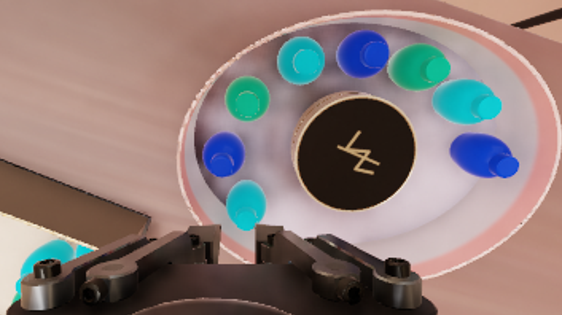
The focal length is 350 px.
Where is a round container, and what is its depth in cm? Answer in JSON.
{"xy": [362, 163], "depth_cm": 21.2}
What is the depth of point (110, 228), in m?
0.224
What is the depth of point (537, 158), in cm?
20.1
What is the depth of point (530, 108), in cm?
19.6
